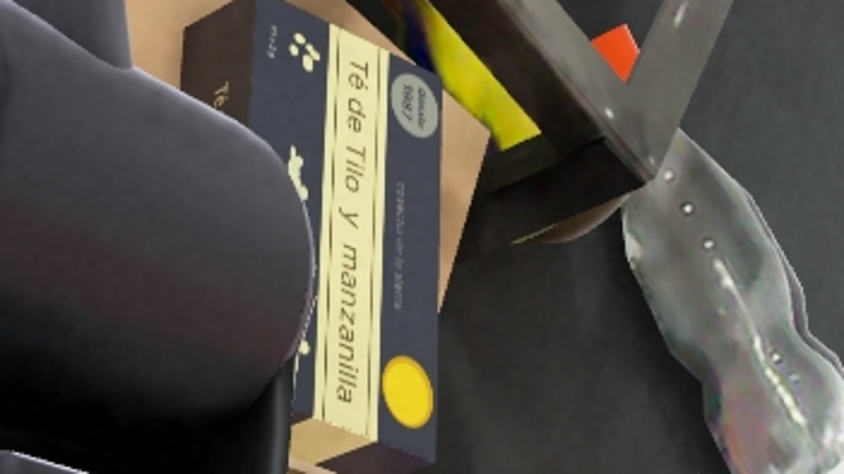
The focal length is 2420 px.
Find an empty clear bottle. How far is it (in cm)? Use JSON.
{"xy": [780, 390], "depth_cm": 111.6}
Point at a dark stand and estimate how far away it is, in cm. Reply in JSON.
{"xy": [515, 32], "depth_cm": 91.5}
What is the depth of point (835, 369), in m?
1.133
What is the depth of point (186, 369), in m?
0.483
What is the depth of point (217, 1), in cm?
89.2
